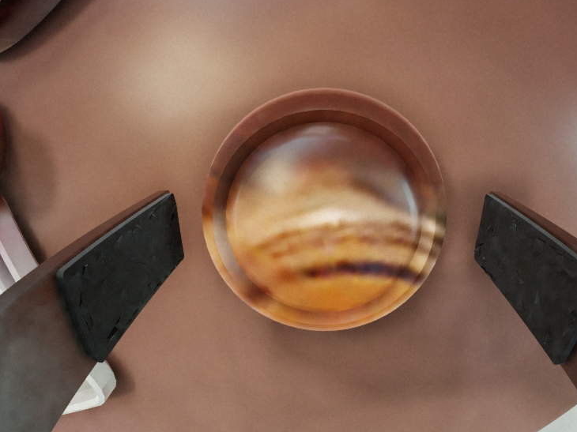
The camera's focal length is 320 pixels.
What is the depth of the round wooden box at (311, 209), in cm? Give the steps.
Actual span ~ 6.0 cm
Edge pixels: (201, 209), (446, 209)
Span in pixels = 446 - 201 = 245 px
Depth = focal length * actual span / span in pixels = 320 * 6.0 / 245 = 7.8 cm
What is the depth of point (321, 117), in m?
0.068
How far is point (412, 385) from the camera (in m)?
0.144
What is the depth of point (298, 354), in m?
0.137
